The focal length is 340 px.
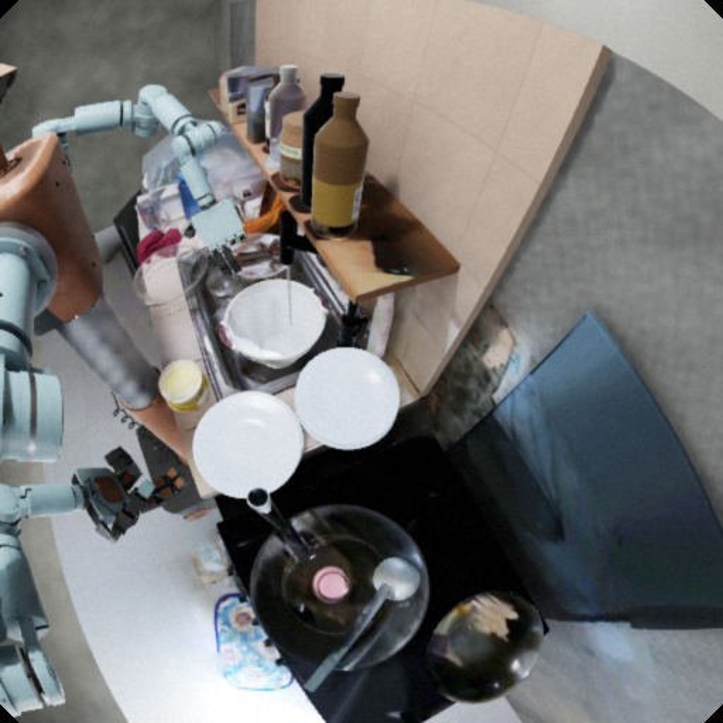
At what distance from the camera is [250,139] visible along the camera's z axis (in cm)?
72.5

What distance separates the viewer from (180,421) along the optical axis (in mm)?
738

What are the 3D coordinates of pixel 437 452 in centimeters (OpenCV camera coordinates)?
(18.7, 22.5, 81.5)

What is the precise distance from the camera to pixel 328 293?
39.06 inches

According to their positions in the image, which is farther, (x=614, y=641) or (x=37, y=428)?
(x=614, y=641)

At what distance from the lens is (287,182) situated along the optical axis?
1.995 feet

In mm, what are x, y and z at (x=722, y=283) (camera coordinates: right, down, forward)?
(361, -78, 200)

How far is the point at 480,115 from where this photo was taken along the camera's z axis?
36.8cm

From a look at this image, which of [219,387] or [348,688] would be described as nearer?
[348,688]

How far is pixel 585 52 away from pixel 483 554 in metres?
0.92

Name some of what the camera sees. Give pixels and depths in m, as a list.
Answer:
- wooden shelf (384, 242): 0.547 m
- brown sauce bottle (338, 213): 0.489 m
- white basin (260, 315): 1.016 m
- stove glass lid (616, 511): 0.373 m
- round cooking pan (372, 644): 0.498 m

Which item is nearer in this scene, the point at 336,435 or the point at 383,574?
the point at 383,574

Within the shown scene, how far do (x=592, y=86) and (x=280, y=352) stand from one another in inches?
39.01

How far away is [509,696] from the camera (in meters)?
1.02

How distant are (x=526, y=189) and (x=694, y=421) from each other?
1.176 ft

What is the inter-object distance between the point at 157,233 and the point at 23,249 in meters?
0.90

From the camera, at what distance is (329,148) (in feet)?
1.30

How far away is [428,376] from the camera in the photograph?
77.7 cm
